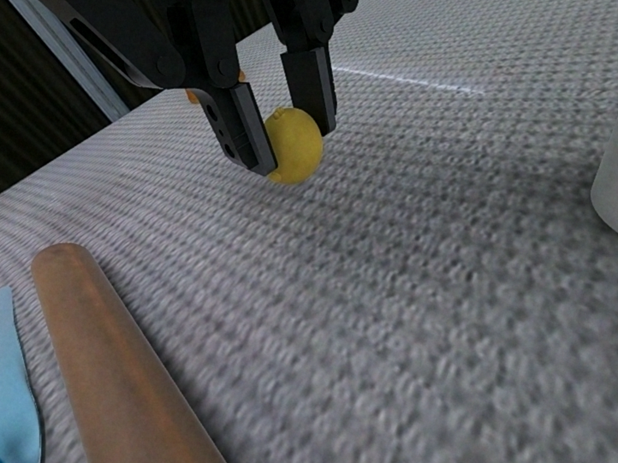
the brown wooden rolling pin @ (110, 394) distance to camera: 3.5 inches
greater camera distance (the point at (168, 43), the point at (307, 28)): The point at (307, 28)
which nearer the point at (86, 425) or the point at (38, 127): The point at (86, 425)
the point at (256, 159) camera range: 4.7 inches
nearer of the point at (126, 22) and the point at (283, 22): The point at (126, 22)
